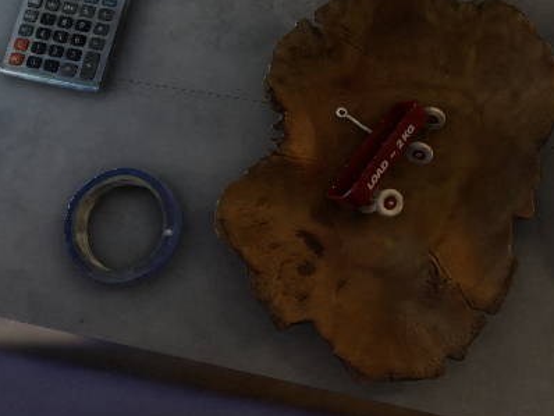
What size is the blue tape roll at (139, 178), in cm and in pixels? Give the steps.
Physical size: about 9.8 cm
Opposite edges: (64, 226), (182, 226)
Size in the image = 182 - 64 = 118 px
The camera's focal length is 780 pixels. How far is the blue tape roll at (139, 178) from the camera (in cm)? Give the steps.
Depth = focal length * physical size / size in the image = 780 * 9.8 / 118 = 64.8 cm
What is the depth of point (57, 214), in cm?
68.3
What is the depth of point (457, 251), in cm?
59.9
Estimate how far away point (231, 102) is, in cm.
69.3
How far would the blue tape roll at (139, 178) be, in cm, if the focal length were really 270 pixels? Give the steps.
Depth = focal length * physical size / size in the image = 270 * 9.8 / 118 = 22.4 cm
